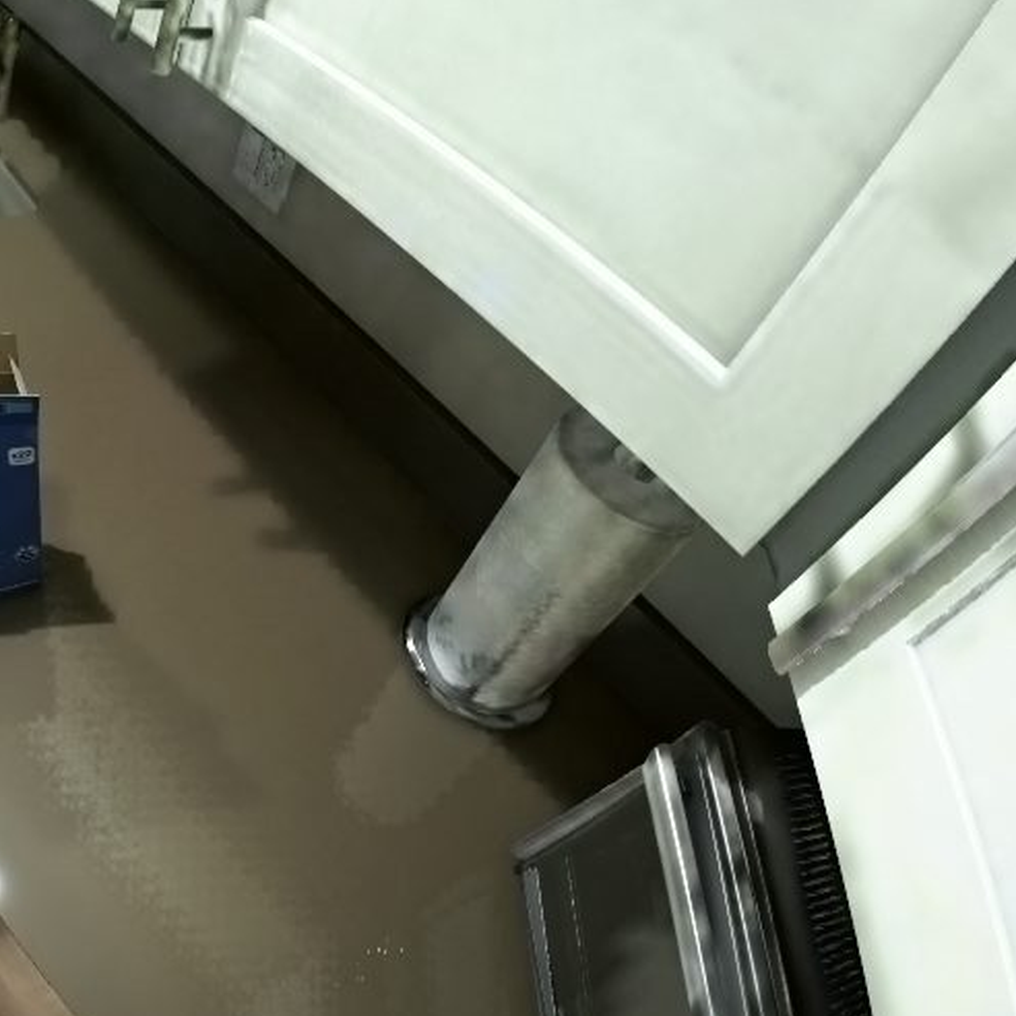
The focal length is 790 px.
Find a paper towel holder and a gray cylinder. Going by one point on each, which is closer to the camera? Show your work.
Paper towel holder: at (533, 711), depth ≈ 76.7 cm
Gray cylinder: at (552, 601), depth ≈ 60.6 cm
Comparison: 60.6 < 76.7
Closer to the camera: gray cylinder
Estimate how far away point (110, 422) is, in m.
0.788
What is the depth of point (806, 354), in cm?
28.0
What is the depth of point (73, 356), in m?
0.822
